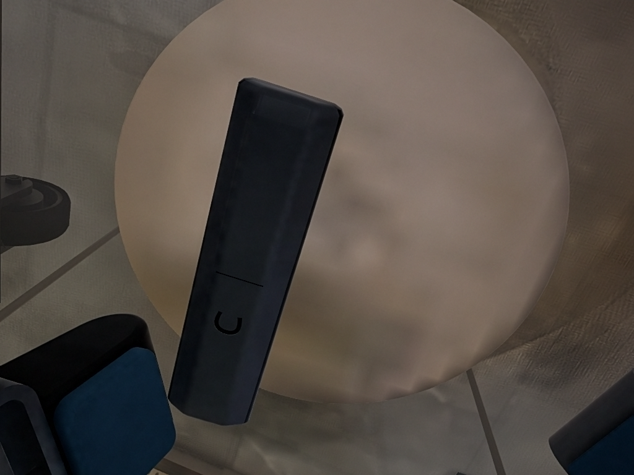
**Question:** Pick the nearer of the spot at pixel 96,408 and the dark rectangular bar at 262,206.
**Answer:** The spot at pixel 96,408

**Question:** The spot at pixel 220,229 — depth?
**Answer:** 21.1 centimeters

**Question:** Which object has the greater depth, the spot at pixel 246,401 or the spot at pixel 82,418?
**Answer:** The spot at pixel 246,401

**Question:** Please report the distance between the lens and the spot at pixel 233,305.
**Answer:** 22.8 centimeters

**Question:** Report the depth value at the spot at pixel 26,458.
**Answer:** 7.3 centimeters

**Question:** Checking: how far is the spot at pixel 309,118 from my camera right now?
**Answer:** 19.0 centimeters

**Question:** How much distance lies between the spot at pixel 220,229 and the dark rectangular bar at 262,206, point to point?
**Answer:** 2.3 centimeters

